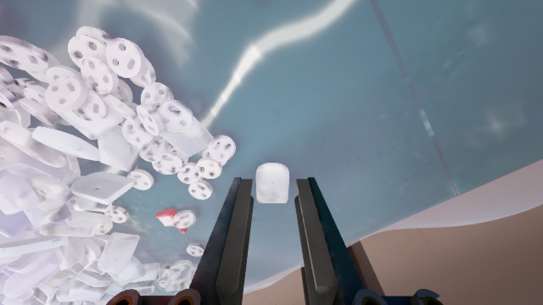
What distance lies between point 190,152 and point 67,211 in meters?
0.11

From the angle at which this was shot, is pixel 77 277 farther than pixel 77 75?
Yes

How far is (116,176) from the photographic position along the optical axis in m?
0.14

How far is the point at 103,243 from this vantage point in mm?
172

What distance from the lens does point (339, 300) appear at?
0.204 feet

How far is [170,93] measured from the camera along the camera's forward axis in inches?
3.96

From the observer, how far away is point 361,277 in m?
0.41

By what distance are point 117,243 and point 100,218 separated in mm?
28

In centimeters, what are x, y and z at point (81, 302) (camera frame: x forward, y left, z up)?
(21.7, 22.7, -17.9)

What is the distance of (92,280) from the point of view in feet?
0.61

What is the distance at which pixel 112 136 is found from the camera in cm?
11.3

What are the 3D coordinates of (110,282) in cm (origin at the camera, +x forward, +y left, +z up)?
(20.7, 18.2, -14.8)

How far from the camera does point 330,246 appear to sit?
75 millimetres

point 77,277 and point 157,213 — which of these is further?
point 77,277

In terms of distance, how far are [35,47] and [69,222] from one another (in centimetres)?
13.7

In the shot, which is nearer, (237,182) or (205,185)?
(237,182)

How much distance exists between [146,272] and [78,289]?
0.08 m

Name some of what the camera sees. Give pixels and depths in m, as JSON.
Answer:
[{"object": "white cover", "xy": [279, 193], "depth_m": 0.125}, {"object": "white half shell", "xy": [82, 188], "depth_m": 0.128}, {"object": "white holed disc", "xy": [120, 56], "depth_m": 0.088}]
